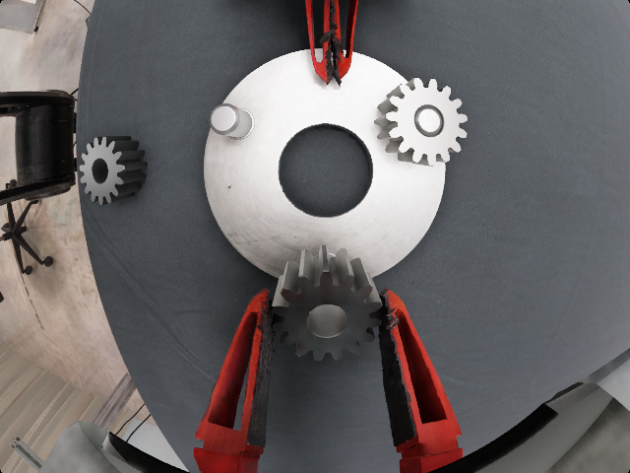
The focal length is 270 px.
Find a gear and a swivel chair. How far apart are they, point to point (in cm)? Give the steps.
Gear: at (330, 303), depth ~ 9.4 cm
Swivel chair: at (47, 260), depth ~ 111.7 cm
Difference in the image plane ~ 171.9 cm
Depth difference = 111.7 - 9.4 = 102.3 cm
Straight-line distance = sqrt(difference in the image plane**2 + depth difference**2) = sqrt(171.9**2 + 102.3**2) = 200.0 cm
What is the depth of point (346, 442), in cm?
23.0
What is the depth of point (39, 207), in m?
1.060
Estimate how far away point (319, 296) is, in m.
0.093
